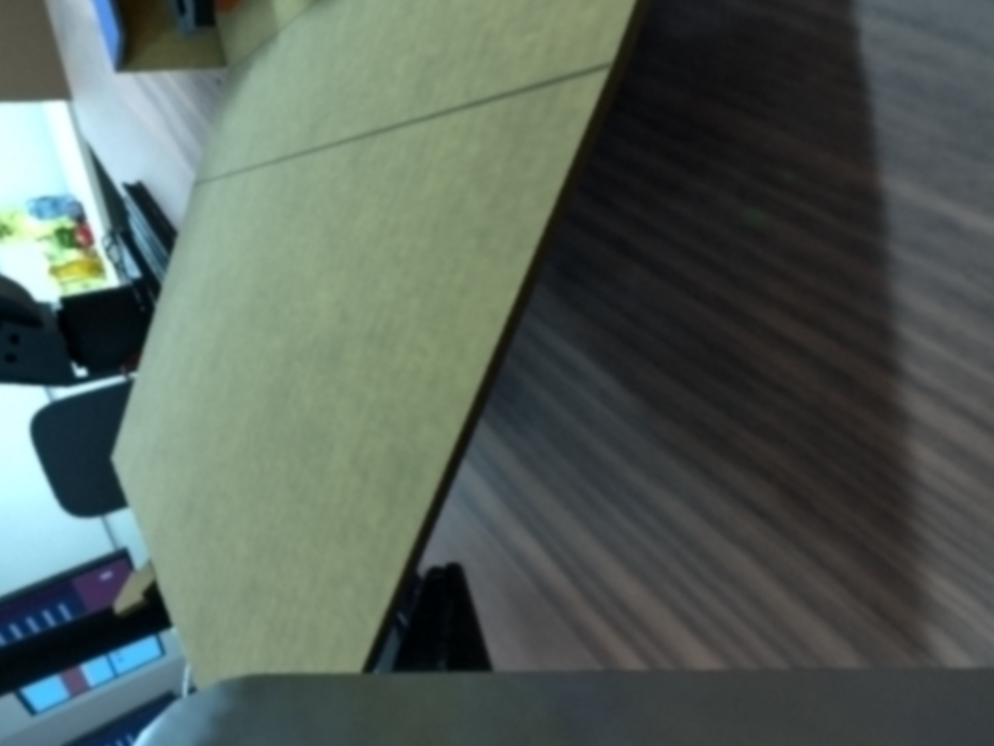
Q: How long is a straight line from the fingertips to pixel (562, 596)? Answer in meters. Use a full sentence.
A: Pixel (562, 596) is located 0.078 m from the end effector's fingertips.
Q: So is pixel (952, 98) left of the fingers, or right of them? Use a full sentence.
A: Relative to the end effector, pixel (952, 98) falls on the right.
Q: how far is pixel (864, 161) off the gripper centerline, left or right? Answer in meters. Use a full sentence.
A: The lateral move that lines the hand up with pixel (864, 161) is 0.061 m to the right.
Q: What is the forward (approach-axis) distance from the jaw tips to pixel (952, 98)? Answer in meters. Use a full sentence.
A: Along the gripper's pointing direction, pixel (952, 98) lies ahead of the fingertips by 0.019 m.
